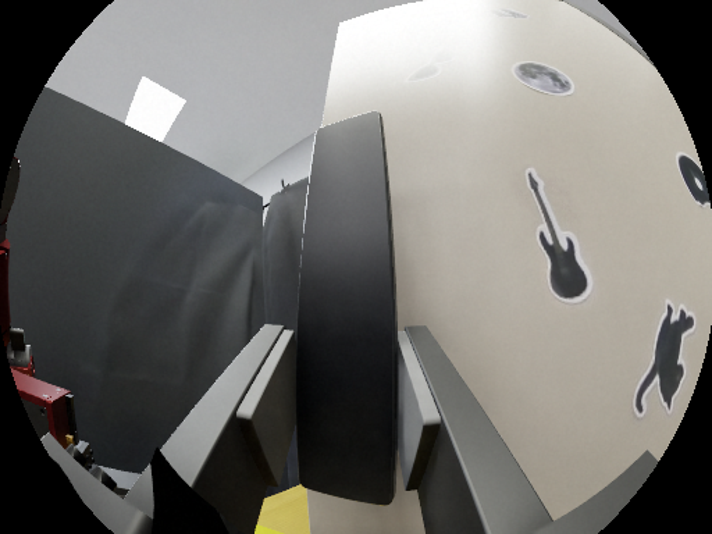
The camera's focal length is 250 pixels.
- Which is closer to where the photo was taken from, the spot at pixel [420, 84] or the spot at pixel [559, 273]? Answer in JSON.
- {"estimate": "spot at pixel [559, 273]"}
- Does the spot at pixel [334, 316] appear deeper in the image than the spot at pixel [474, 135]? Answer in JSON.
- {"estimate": false}
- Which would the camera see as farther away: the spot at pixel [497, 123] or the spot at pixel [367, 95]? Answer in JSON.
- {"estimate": "spot at pixel [367, 95]"}
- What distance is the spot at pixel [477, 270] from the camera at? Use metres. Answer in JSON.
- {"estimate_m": 0.089}
